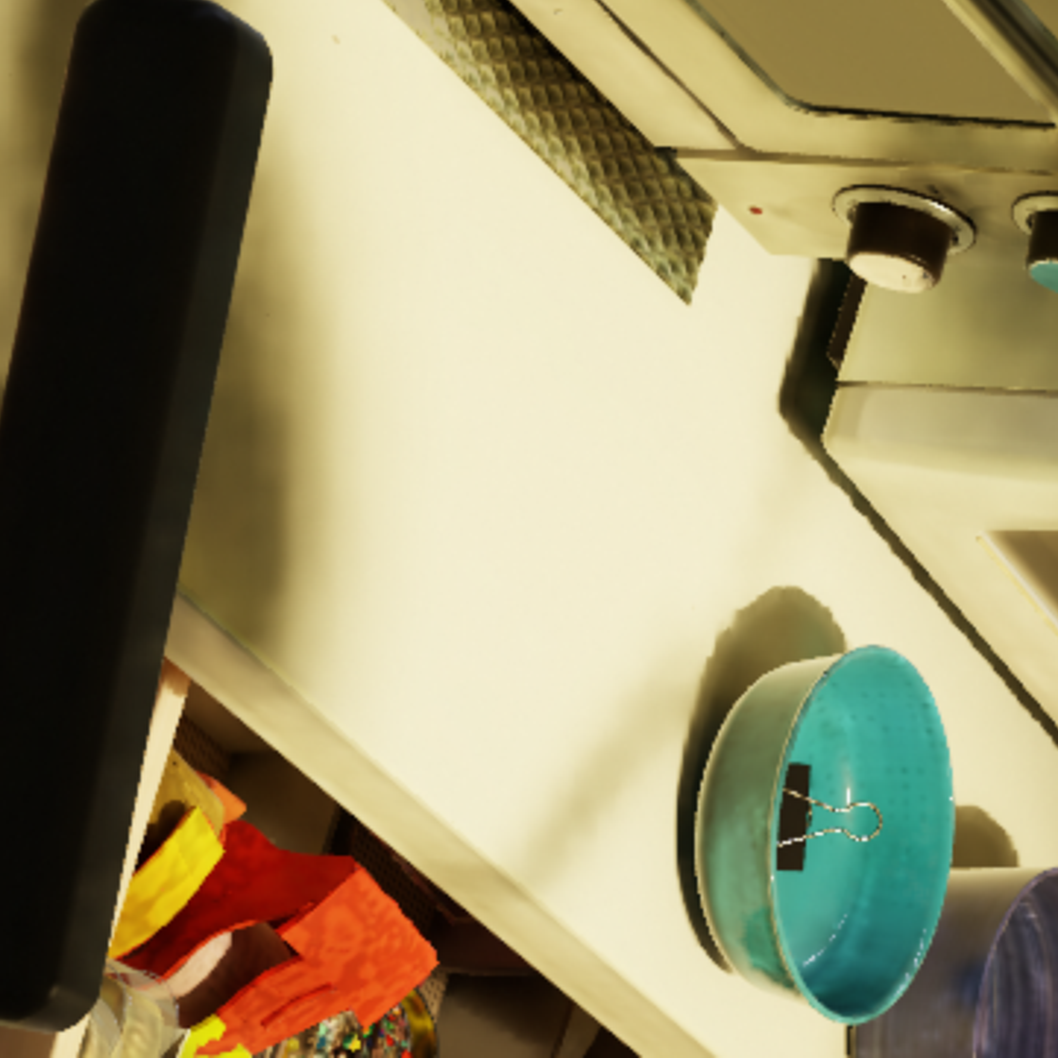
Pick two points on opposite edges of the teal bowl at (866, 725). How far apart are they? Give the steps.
True size ~ 11.0 cm
Edges: (825, 657), (825, 1016)
Size in pixels = 1016 - 657 = 359 px
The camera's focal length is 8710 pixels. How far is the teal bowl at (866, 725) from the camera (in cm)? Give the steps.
Distance = focal length * true size / size in pixels = 8710 * 11.0 / 359 = 266.9 cm
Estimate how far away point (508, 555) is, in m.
2.573
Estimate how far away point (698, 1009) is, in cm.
268.5
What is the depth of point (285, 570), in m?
2.465
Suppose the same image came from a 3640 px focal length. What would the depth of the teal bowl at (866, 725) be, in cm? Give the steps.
Distance = focal length * true size / size in pixels = 3640 * 11.0 / 359 = 111.5 cm
